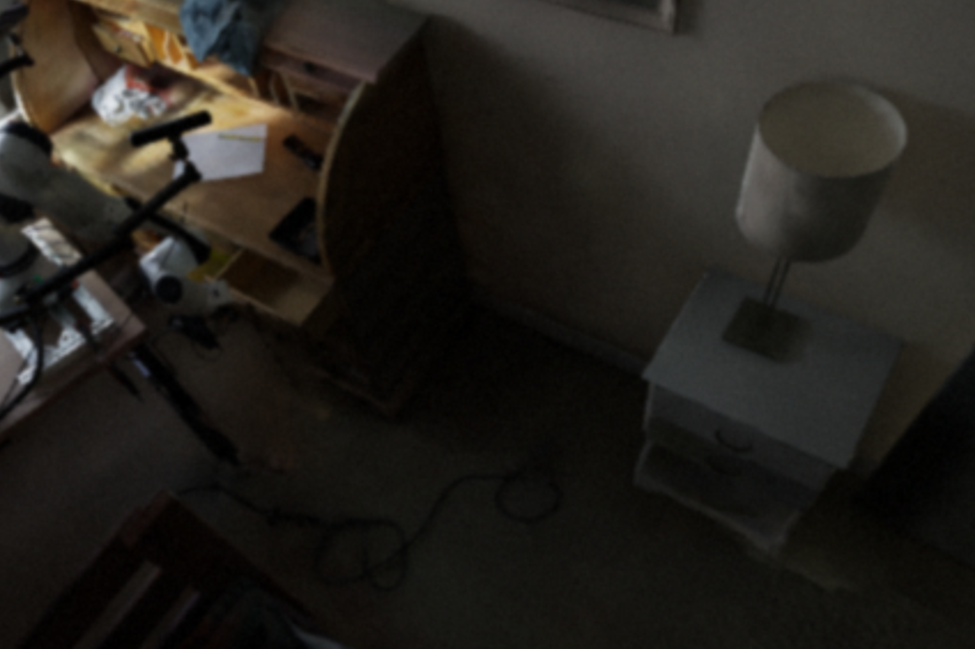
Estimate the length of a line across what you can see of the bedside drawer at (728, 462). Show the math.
Physical span ~ 45.1 cm
Endpoints: (646, 423), (809, 502)
Apparent span = sqrt((809 - 646)**2 + (502 - 423)**2) = 181 px
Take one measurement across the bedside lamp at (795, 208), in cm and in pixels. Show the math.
Physical span ~ 64.0 cm
Endpoints: (733, 342), (853, 85)
Apparent span = sqrt((853 - 733)**2 + (342 - 85)**2) = 284 px
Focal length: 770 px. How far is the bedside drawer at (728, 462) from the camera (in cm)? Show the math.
Depth = focal length * physical span / apparent span = 770 * 45.1 / 181 = 191.9 cm
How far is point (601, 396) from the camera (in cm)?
266.3
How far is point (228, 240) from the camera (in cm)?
222.9
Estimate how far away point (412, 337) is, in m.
2.595
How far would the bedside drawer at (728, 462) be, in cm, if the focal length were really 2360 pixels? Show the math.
Depth = focal length * physical span / apparent span = 2360 * 45.1 / 181 = 588.0 cm
